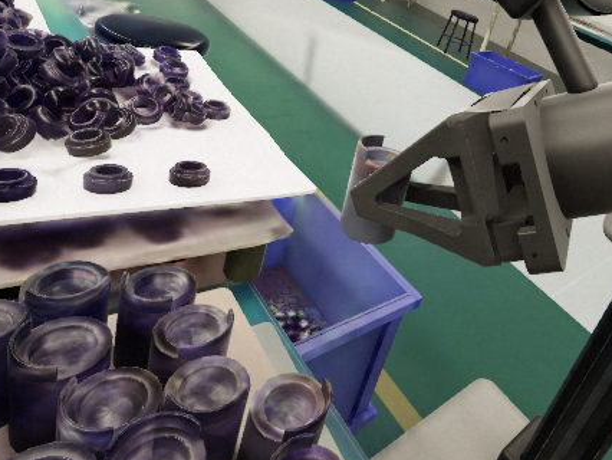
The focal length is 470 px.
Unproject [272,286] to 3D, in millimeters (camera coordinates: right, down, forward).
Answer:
(-32, 89, 987)

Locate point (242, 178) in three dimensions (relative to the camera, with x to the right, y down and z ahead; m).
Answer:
(-0.037, -0.044, 0.382)

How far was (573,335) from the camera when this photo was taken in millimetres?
1458

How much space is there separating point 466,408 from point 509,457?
0.168 meters

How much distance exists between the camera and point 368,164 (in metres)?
0.229

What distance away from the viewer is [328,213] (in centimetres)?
86.9

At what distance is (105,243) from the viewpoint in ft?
1.184

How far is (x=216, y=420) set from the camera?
8.35 inches

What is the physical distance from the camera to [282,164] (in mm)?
414

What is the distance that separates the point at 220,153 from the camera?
414 mm

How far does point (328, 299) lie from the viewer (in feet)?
3.010

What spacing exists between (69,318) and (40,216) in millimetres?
94

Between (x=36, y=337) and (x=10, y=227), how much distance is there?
0.152 m

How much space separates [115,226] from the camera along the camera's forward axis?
14.77 inches

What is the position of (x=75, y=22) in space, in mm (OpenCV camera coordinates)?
(-317, -326, 803)
